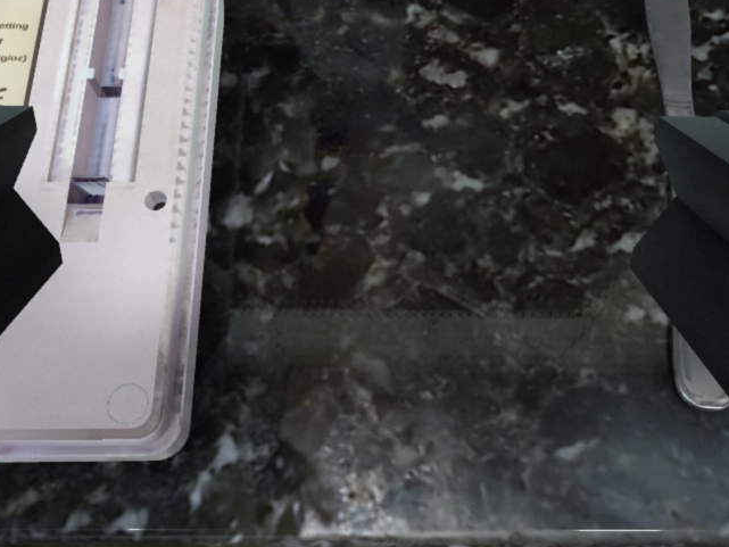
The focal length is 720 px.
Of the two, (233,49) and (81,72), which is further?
(233,49)

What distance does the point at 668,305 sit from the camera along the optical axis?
8.7 centimetres

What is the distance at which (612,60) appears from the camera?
28.1 centimetres

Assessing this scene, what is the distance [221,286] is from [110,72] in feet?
0.273

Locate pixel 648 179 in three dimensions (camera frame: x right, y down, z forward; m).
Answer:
(0.105, -0.035, 0.262)

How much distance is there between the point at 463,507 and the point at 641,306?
0.092m

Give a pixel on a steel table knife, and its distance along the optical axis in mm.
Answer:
(676, 83), 274 mm

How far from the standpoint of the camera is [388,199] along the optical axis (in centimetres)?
26.0

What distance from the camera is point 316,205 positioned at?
25.9 cm

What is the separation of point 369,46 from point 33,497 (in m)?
0.198

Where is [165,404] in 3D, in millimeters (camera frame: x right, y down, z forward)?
(-55, 36, 199)

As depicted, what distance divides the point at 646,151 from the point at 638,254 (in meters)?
0.188

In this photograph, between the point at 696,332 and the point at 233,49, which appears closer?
the point at 696,332

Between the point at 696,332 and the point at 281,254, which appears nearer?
the point at 696,332

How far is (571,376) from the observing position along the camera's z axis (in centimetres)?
23.7

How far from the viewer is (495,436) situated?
9.06 inches

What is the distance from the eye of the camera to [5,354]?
0.202 meters

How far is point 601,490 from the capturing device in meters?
0.224
